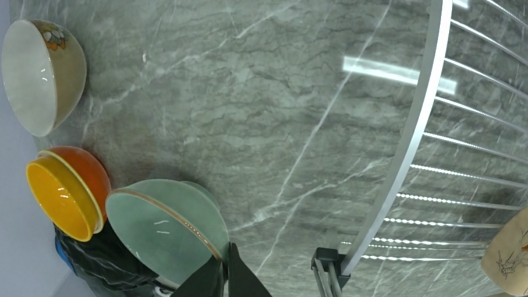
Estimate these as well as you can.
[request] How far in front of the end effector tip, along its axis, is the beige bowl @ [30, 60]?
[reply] Approx. 1.9 cm
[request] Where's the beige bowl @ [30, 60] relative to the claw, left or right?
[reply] Left
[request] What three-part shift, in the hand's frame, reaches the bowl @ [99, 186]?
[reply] 13.6 cm left, then 4.8 cm up, then 4.6 cm forward
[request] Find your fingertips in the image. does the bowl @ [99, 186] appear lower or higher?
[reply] Higher
